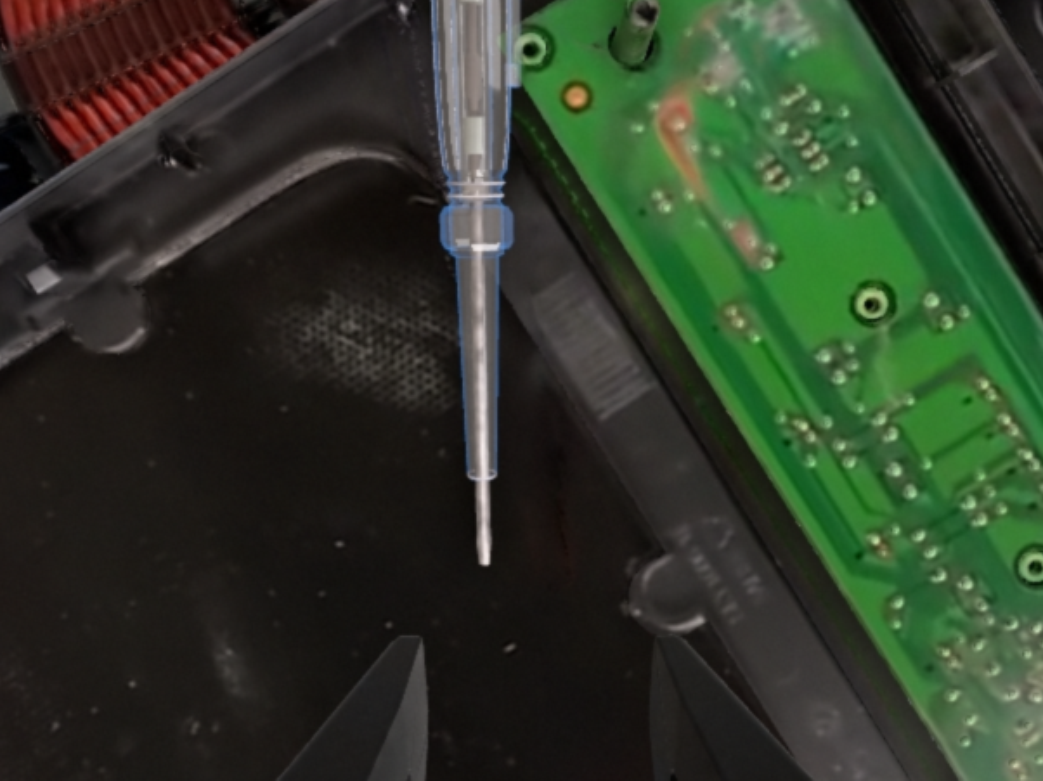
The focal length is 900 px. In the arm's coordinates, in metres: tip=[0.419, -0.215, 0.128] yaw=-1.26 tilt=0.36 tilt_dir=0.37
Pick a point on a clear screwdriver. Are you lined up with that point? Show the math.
Clear screwdriver: at (480, 70)
Where the gripper would land: (541, 504)
Gap right in the picture ≈ -0.011 m
Gap up in the picture ≈ 0.087 m
Picture right, in the arm's axes = (cos(yaw), sin(yaw)) = (cos(-1.26), sin(-1.26)) = (0.306, -0.952)
Picture up, in the arm's axes = (-sin(yaw), cos(yaw)) = (0.952, 0.306)
Move = gap right × picture right + gap up × picture up = -0.011 × (0.306, -0.952) + 0.087 × (0.952, 0.306) = (0.079, 0.037) m
Target = tip + move = (0.419, -0.215) + (0.079, 0.037) = (0.498, -0.178) m
Length of the move = √(0.079² + 0.037²) = 0.087 m
Lined up (within 0.02 m)? 0.087 ≥ 0.02, so no
